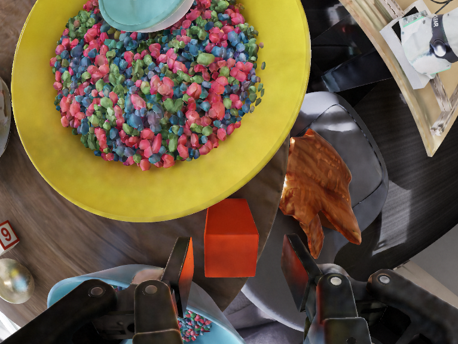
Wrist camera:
How far away along the pointing direction is the teal spoon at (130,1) from the gripper fingertips? Use inches. Number only.

1.1

left or right of the jaws: the teal spoon

left

How far sideways must you move the gripper to be aligned with point (0,46)? Use inches. Number only. Count right as positive.

-10.7

